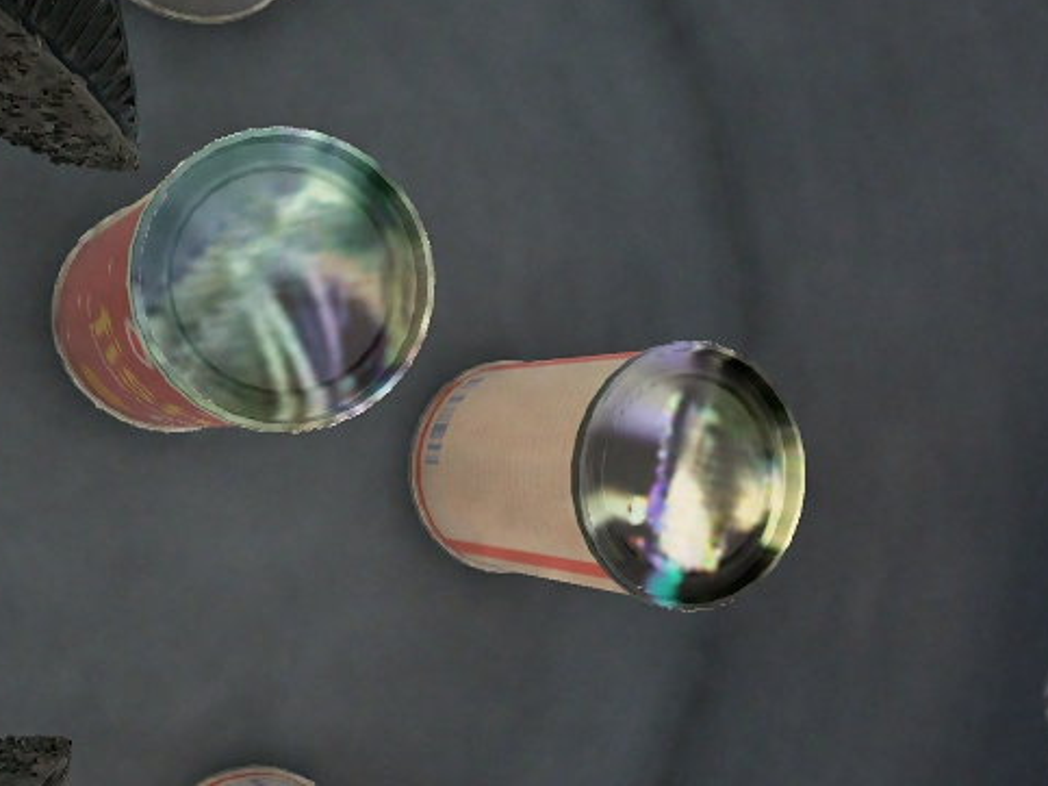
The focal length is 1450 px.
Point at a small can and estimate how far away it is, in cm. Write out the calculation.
Location: (278, 302)
Edge pixels: (243, 132), (243, 427)
Size in the image = 427 - 132 = 295 px
True size ≈ 4.8 cm
Depth = focal length · true size / size in the image = 1450 · 4.8 / 295 = 23.6 cm
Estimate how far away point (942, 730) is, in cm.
31.6
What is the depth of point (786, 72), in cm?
36.6
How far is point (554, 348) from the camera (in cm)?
36.1
